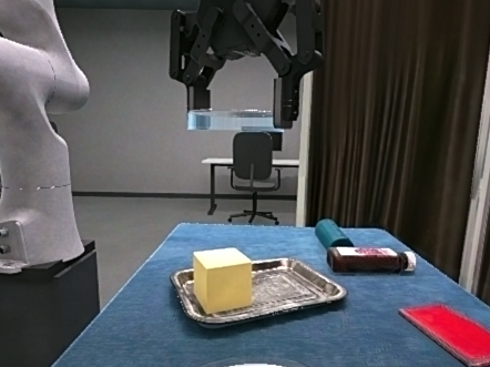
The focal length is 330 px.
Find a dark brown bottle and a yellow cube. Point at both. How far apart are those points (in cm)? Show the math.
Dark brown bottle: pixel (364, 258), depth ≈ 60.9 cm
Yellow cube: pixel (233, 278), depth ≈ 46.7 cm
Offset in the image plane ≈ 23.7 cm
Depth offset = 60.9 - 46.7 = 14.2 cm
Straight-line distance = √(offset in the image plane² + depth offset²) = √(23.7² + 14.2²) = 27.6 cm
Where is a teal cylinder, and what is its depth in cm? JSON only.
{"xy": [339, 240], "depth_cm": 69.7}
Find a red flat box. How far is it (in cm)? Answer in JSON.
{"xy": [432, 323], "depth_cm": 44.1}
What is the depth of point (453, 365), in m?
0.367
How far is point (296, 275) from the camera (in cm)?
60.3
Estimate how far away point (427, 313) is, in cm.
46.7
